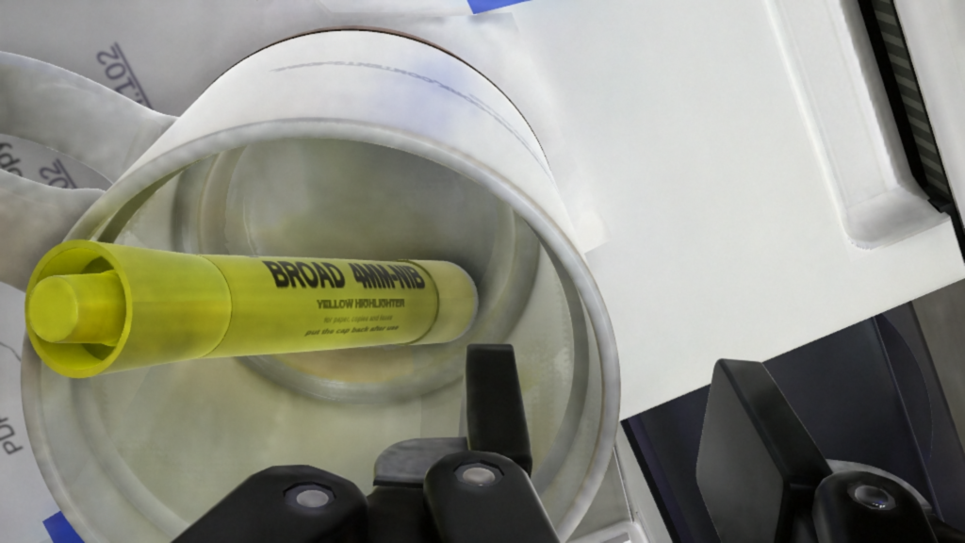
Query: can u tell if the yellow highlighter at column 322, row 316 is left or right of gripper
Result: Left
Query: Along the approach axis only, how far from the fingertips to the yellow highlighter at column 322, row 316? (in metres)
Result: 0.023 metres
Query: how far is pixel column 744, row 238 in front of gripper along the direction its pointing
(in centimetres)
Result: 11.0 centimetres
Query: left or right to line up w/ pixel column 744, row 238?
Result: Right
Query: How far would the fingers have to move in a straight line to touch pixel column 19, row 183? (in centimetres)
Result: 9.4 centimetres
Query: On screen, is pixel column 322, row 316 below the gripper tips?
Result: No
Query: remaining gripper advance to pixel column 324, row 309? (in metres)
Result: 0.024 metres
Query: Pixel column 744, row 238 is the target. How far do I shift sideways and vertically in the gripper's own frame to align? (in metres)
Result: 0.052 metres to the right, 0.010 metres down
